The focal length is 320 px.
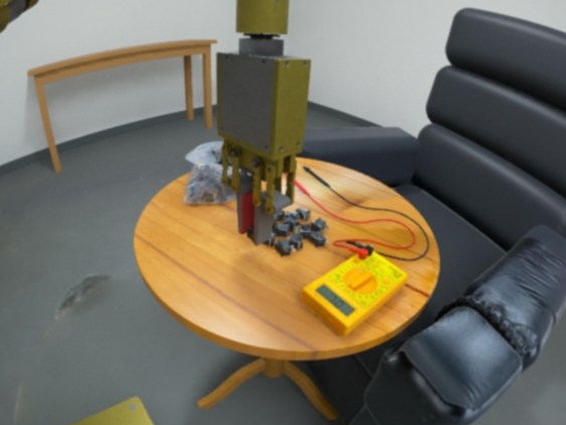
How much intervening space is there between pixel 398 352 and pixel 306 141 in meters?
0.536

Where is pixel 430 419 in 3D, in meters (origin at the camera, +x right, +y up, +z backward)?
(0.158, -0.207, -0.255)

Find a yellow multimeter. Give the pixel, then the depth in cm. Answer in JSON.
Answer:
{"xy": [326, 295], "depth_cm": 33.6}

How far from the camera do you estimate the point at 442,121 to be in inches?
35.47

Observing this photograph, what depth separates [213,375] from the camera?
804mm

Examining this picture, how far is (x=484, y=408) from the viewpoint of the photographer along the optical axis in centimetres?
23.3

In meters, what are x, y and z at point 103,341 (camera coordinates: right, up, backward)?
(-0.571, -0.405, -0.839)

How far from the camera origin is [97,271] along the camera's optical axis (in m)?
1.100

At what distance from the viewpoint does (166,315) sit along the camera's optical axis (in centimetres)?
96.6

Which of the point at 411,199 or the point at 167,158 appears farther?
the point at 167,158

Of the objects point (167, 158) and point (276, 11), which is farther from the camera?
point (167, 158)

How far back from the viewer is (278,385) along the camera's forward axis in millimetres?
798

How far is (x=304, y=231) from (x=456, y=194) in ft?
2.095

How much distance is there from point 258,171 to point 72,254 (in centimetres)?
124.5

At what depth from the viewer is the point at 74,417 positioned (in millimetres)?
606

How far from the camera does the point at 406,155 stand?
0.856 m

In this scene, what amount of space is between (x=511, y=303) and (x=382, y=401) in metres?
0.208

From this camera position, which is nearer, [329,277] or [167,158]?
[329,277]
